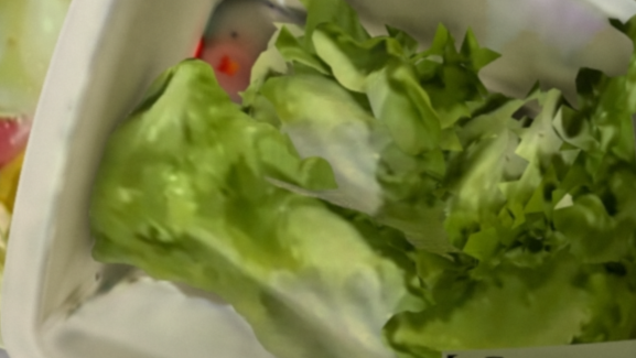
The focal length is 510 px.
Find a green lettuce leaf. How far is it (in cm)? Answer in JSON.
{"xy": [407, 110], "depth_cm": 15.7}
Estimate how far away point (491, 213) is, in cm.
26.1
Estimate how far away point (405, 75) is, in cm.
15.4
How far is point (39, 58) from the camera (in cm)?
20.7
